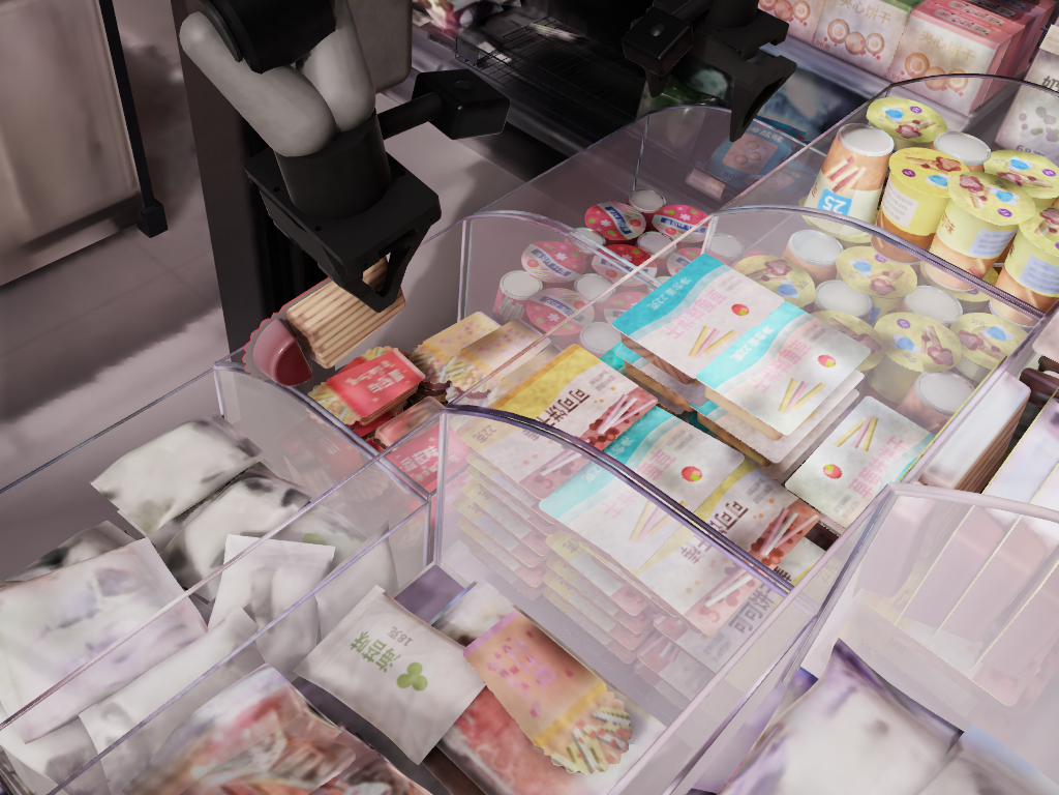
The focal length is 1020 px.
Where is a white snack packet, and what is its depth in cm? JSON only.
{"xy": [372, 651], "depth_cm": 63.5}
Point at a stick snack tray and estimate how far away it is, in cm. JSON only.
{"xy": [310, 324], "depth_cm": 61.0}
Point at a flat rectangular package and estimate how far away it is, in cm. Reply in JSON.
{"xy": [782, 351], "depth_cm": 73.0}
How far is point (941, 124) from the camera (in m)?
0.907
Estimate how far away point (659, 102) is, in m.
2.222
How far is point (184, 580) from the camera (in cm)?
75.2
